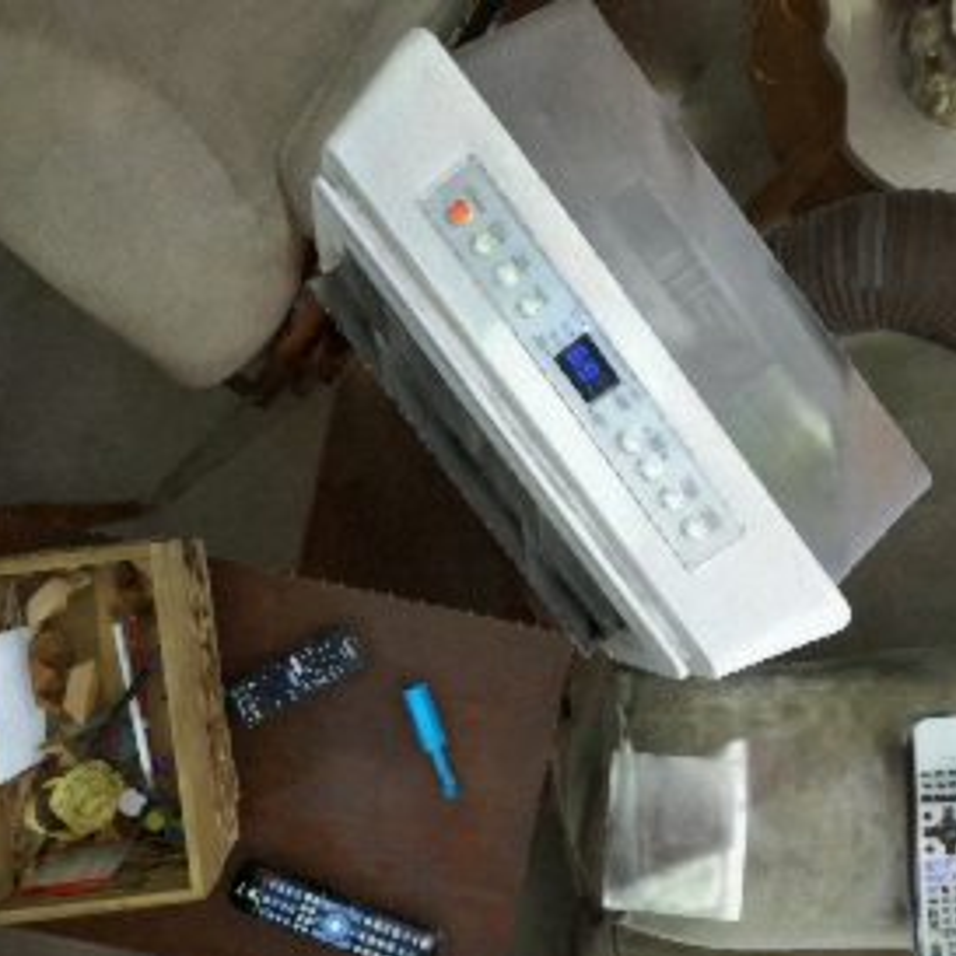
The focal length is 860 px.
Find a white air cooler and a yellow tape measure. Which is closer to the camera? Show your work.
White air cooler: at (555, 162), depth ~ 58.1 cm
Yellow tape measure: at (82, 789), depth ~ 78.0 cm
Depths: 58.1 < 78.0
Closer to the camera: white air cooler
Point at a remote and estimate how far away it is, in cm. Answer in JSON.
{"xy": [940, 845], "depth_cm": 68.2}
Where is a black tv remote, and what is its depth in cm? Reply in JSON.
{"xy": [379, 936], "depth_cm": 80.8}
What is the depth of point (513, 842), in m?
0.83
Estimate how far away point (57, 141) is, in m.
0.90
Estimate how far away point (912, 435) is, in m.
1.41
